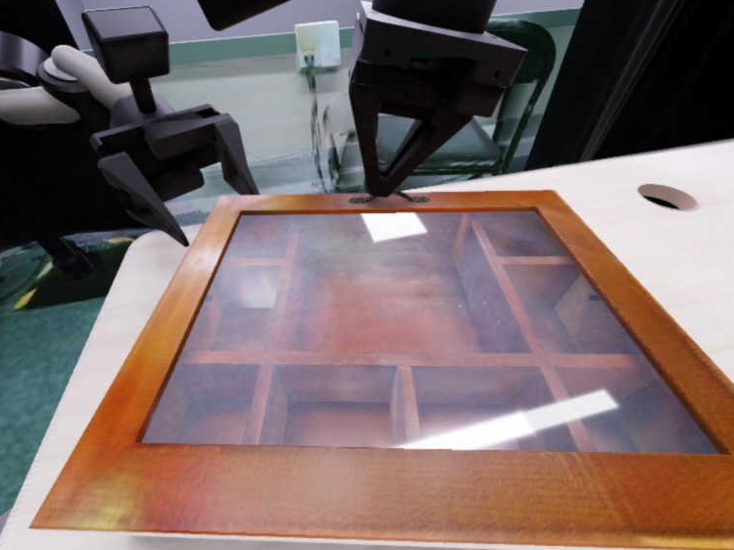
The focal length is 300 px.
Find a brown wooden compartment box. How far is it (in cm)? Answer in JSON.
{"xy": [586, 415], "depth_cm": 11.6}
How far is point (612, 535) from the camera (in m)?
0.089
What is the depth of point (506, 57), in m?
0.115
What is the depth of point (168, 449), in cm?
10.9
